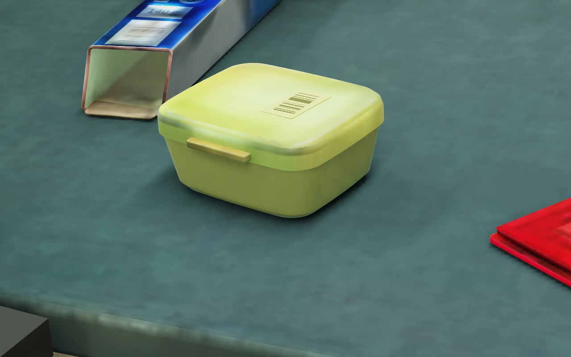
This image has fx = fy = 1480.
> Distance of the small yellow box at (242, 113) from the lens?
About 698 mm
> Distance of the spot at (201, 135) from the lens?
About 696 mm
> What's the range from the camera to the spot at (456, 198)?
About 707 mm
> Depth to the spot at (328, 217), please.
About 697 mm
